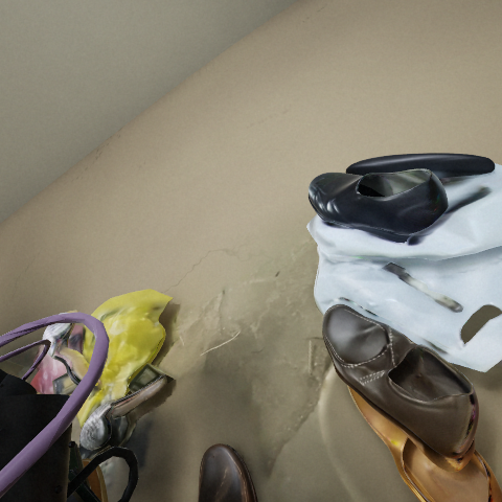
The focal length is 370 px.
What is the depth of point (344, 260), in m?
0.63
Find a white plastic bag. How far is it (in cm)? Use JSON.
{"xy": [453, 252], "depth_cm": 51.7}
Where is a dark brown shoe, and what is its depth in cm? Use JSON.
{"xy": [441, 429], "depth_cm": 40.8}
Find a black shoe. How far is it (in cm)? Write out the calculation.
Location: (373, 192)
Edges: (314, 210), (448, 204)
Apparent size = √((448 − 314)² + (210 − 204)²) = 134 px
Physical size ≈ 21.1 cm
Distance = focal length × physical size / apparent size = 370 × 21.1 / 134 = 58.3 cm
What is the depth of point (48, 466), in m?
0.18
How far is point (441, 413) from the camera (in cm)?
40.7
